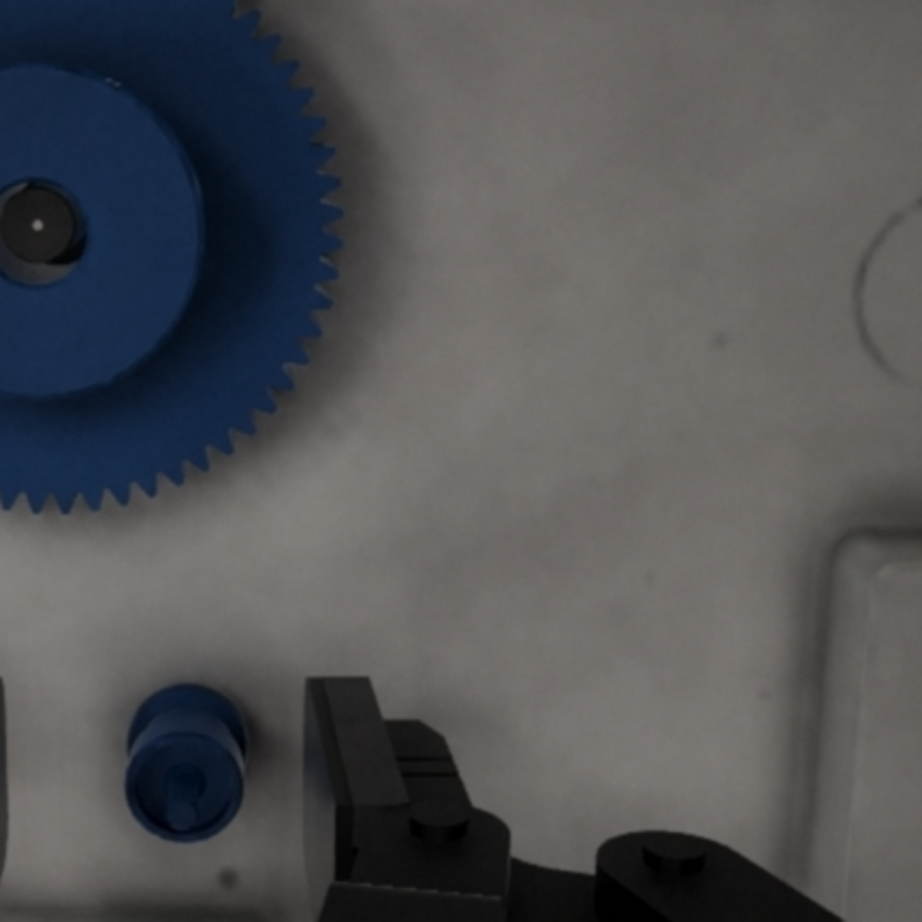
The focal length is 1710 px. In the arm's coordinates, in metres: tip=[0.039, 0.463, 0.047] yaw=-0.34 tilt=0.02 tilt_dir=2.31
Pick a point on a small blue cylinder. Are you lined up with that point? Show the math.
Small blue cylinder: pixel (197, 784)
Going straight down, the gripper lands at: (156, 757)
Offset right in the image ≈ 0.005 m
Offset up in the image ≈ -0.002 m
Image right, in the arm's axes = (cos(yaw), sin(yaw)) = (cos(-0.34), sin(-0.34)) = (0.943, -0.333)
Image up, in the arm's axes = (-sin(yaw), cos(yaw)) = (0.333, 0.943)
Move = offset right × image right + offset up × image up = 0.005 × (0.943, -0.333) + (-0.002) × (0.333, 0.943) = (0.004, -0.004) m
Goal = tip + move = (0.039, 0.463) + (0.004, -0.004) = (0.043, 0.459) m
Length of the move = √(0.004² + (-0.004)²) = 0.006 m
Lined up (within 0.02 m)? 0.006 < 0.02, so yes
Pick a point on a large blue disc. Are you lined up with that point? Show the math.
Large blue disc: pixel (150, 398)
Going straight down, the gripper lands at: (156, 757)
Offset right in the image ≈ 0.000 m
Offset up in the image ≈ 0.039 m
Image right, in the arm's axes = (cos(yaw), sin(yaw)) = (cos(-0.34), sin(-0.34)) = (0.943, -0.333)
Image up, in the arm's axes = (-sin(yaw), cos(yaw)) = (0.333, 0.943)
Move = offset right × image right + offset up × image up = 0.000 × (0.943, -0.333) + 0.039 × (0.333, 0.943) = (0.013, 0.037) m
Goal = tip + move = (0.039, 0.463) + (0.013, 0.037) = (0.052, 0.500) m
Length of the move = √(0.013² + 0.037²) = 0.039 m
Lined up (within 0.02 m)? 0.039 ≥ 0.02, so no
